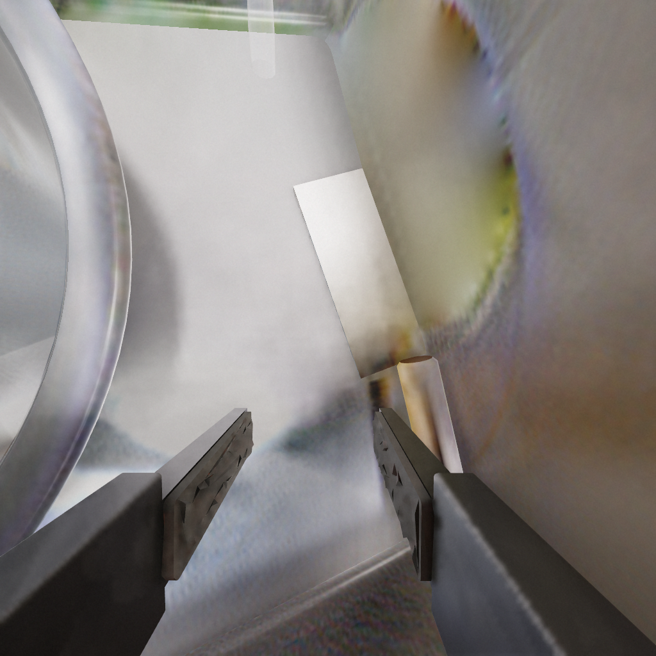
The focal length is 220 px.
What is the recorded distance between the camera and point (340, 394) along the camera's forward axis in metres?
0.156

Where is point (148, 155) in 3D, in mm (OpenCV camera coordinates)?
(-120, -116, 145)

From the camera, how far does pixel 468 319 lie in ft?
0.405

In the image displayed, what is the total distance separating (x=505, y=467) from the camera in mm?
123

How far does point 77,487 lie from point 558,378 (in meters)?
0.255

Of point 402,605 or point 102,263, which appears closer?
point 102,263

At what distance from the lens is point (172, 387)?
143 mm

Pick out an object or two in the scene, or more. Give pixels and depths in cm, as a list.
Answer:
- cleaver (350, 273): 15.9 cm

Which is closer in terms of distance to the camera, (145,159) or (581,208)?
(581,208)

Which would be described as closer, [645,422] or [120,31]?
[645,422]

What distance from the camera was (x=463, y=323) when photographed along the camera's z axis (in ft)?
0.418

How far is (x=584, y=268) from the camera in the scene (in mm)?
74

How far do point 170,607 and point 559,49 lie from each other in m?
0.301

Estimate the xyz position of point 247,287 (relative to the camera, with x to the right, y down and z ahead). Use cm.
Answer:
(-5.7, -2.9, 15.3)

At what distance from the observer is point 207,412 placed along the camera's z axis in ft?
0.475

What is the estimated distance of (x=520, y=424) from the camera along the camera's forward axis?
0.357 feet

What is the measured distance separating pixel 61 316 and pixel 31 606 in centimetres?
7.3

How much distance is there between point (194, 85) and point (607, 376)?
0.275 metres
